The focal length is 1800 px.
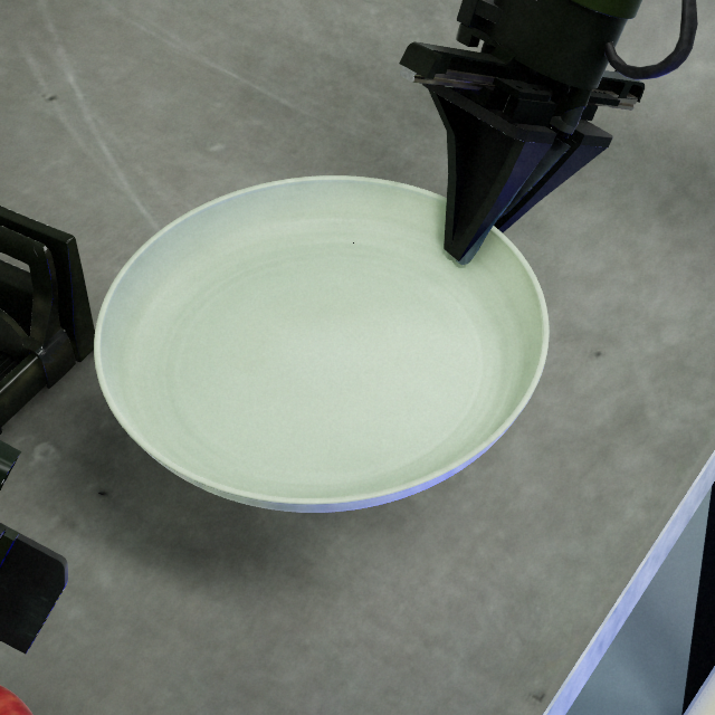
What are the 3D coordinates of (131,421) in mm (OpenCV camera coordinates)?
(-95, 27, 759)

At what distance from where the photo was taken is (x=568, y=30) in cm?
76.3

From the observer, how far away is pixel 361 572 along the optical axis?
85.2 cm

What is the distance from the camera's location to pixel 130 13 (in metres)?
1.207

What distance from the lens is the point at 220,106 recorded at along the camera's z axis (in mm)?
1127

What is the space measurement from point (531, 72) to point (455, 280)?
4.18 inches

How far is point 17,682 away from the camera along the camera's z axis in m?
0.815

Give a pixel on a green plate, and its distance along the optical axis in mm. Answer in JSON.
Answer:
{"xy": [335, 311], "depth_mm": 815}

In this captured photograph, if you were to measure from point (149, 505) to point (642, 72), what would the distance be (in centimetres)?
32.2

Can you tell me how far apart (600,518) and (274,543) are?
15.8cm

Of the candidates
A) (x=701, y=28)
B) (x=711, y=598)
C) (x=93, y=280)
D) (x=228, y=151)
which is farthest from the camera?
(x=711, y=598)

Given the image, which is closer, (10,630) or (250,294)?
(10,630)

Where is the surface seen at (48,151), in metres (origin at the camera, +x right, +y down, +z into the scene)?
(-0.189, -0.126, 1.102)

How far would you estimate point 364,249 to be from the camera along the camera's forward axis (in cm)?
84.2

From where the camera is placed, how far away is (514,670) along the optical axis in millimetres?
807

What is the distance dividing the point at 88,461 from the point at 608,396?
0.268 metres

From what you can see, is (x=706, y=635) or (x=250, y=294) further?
(x=706, y=635)

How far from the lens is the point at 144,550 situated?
0.868 m
